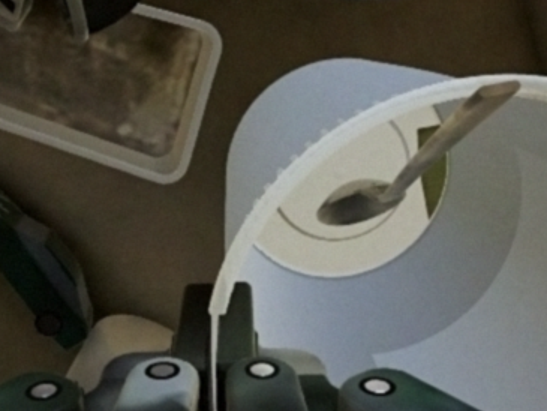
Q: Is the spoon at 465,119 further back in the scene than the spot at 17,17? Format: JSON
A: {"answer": false}
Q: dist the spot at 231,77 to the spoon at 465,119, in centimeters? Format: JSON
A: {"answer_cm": 14.3}
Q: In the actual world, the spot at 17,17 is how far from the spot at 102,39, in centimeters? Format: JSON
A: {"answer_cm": 3.7}
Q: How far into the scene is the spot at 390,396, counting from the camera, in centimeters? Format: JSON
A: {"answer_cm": 12.1}
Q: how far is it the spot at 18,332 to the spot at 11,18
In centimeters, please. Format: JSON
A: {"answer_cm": 12.7}
